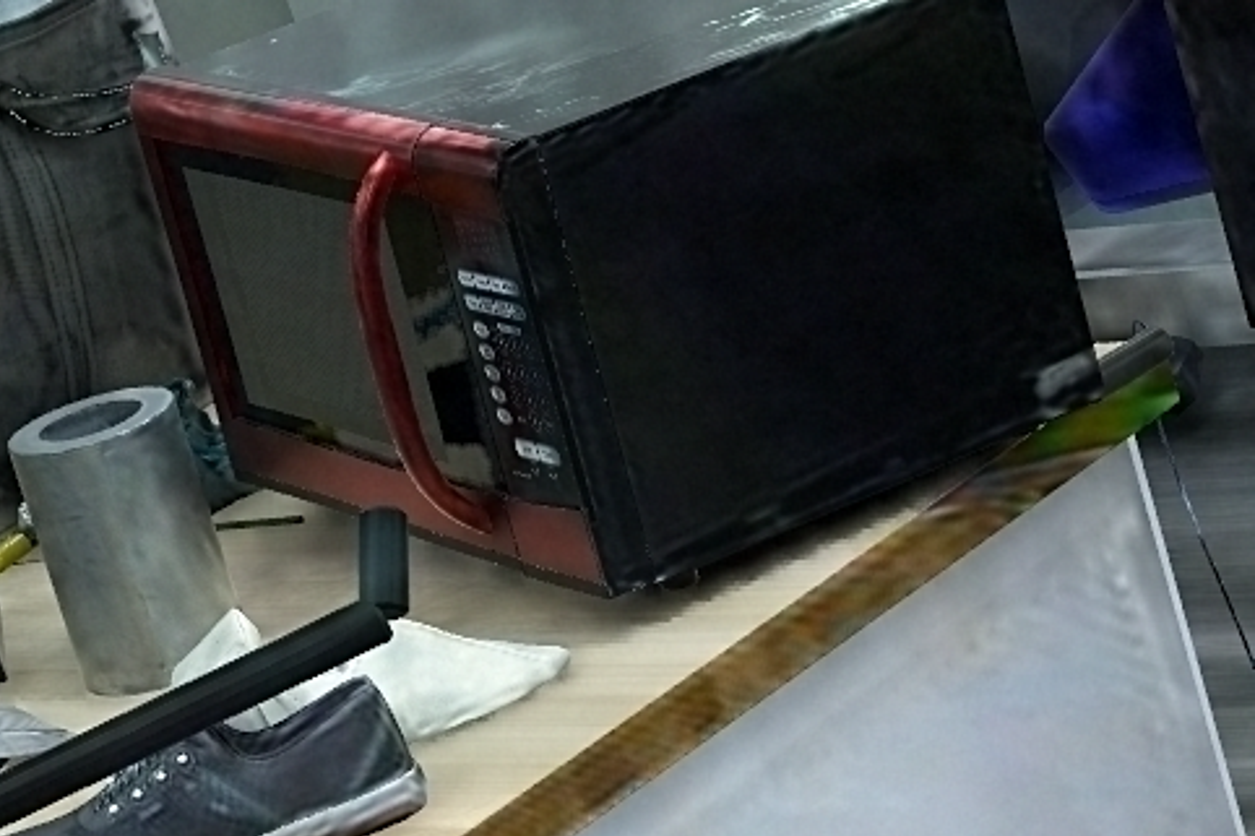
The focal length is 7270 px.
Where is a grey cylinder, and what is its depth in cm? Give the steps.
Location: (123, 535)
Edge pixels: (47, 569), (210, 516)
Size in pixels = √((210 - 47)² + (569 - 516)²) = 171 px
Real size ≈ 9.9 cm
Distance = focal length · real size / size in pixels = 7270 · 9.9 / 171 = 420.9 cm
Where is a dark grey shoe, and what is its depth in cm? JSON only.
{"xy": [154, 832], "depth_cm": 383.0}
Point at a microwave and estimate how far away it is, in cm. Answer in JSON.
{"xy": [743, 186], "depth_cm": 401.4}
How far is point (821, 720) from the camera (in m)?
4.057
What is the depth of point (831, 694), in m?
4.064
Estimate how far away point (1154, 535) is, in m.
4.299
